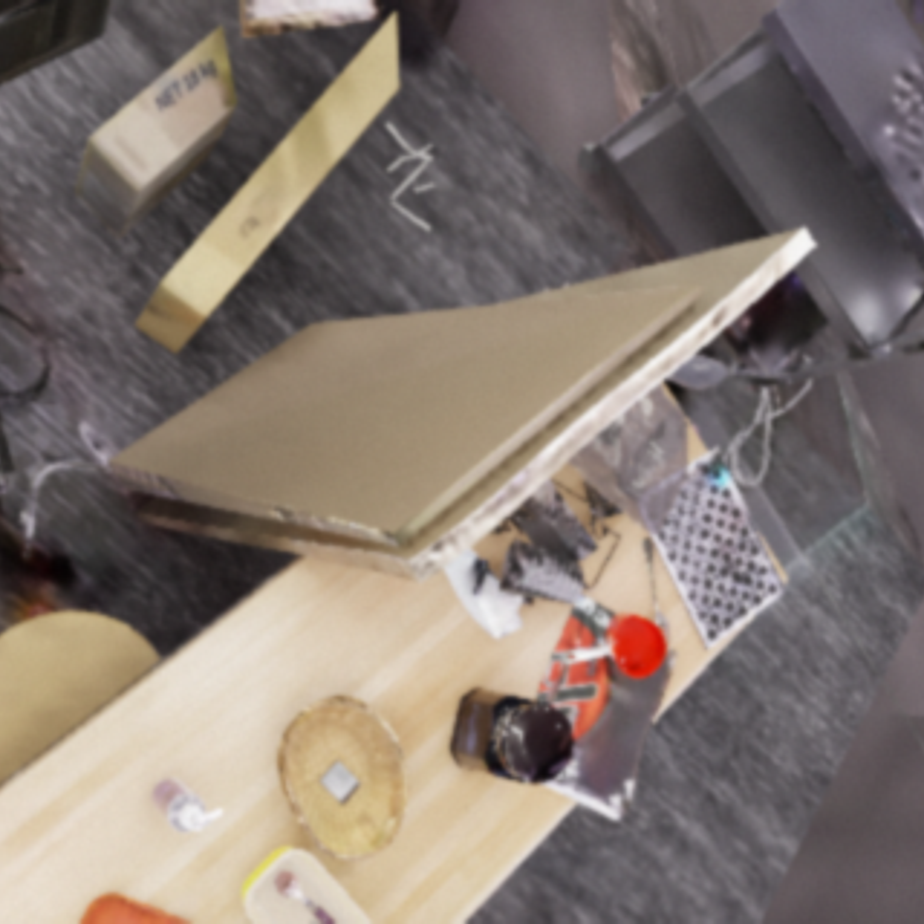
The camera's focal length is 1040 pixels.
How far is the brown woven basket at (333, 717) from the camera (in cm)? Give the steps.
Actual span ~ 23.0 cm
Opposite edges: (317, 701), (377, 853)
Span in pixels = sqrt((377 - 317)**2 + (853 - 701)**2) = 163 px
Distance = focal length * actual span / span in pixels = 1040 * 23.0 / 163 = 146.7 cm
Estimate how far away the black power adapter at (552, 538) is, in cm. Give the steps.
Actual span ~ 17.1 cm
Opposite edges: (542, 600), (560, 497)
Span in pixels = sqrt((560 - 542)**2 + (600 - 497)**2) = 105 px
Distance = focal length * actual span / span in pixels = 1040 * 17.1 / 105 = 169.4 cm
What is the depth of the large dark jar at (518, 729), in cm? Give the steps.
Actual span ~ 11.6 cm
Opposite edges: (507, 779), (526, 698)
Span in pixels = sqrt((526 - 507)**2 + (779 - 698)**2) = 83 px
Distance = focal length * actual span / span in pixels = 1040 * 11.6 / 83 = 145.3 cm
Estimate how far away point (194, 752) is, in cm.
144.8
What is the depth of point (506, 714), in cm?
151.3
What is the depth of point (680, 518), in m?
1.85
